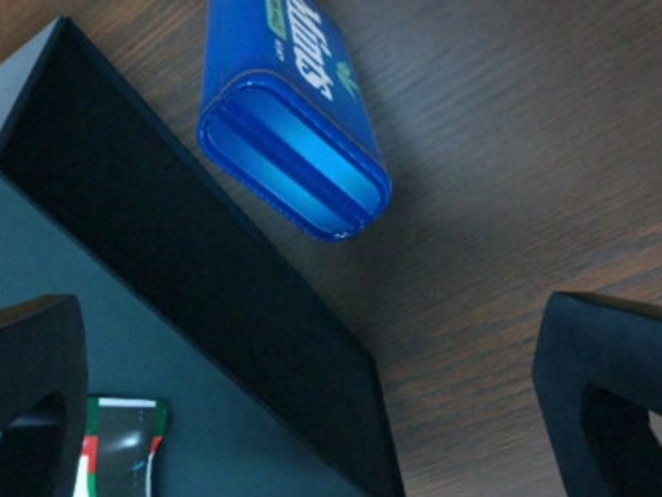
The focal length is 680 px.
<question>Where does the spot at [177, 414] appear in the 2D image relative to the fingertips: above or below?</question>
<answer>below</answer>
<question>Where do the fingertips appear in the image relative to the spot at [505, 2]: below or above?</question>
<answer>below</answer>
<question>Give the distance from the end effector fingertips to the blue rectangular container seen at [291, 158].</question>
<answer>about 5.2 cm</answer>
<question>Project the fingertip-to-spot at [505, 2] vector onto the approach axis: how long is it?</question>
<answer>about 12.9 cm</answer>
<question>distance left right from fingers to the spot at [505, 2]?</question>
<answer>right: 6.4 cm</answer>
